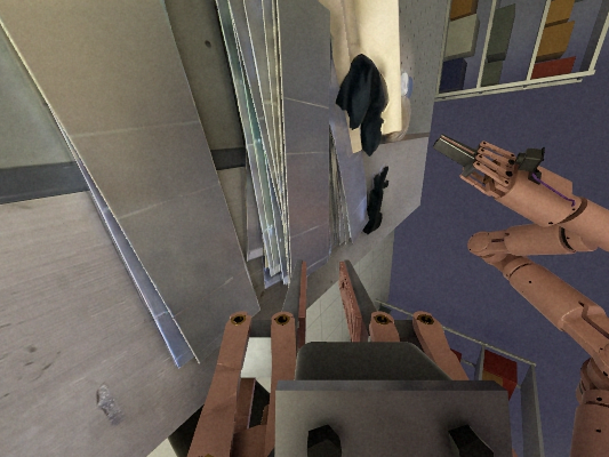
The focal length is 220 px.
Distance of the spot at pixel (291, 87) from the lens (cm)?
approx. 26.9 cm
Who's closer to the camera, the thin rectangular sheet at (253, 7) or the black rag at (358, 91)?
the thin rectangular sheet
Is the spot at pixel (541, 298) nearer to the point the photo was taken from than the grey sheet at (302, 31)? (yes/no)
no
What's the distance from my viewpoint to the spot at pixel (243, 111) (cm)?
approx. 25.6 cm
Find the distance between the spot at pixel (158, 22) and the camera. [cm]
approx. 18.2 cm
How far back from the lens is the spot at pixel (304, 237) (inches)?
approx. 13.6 in
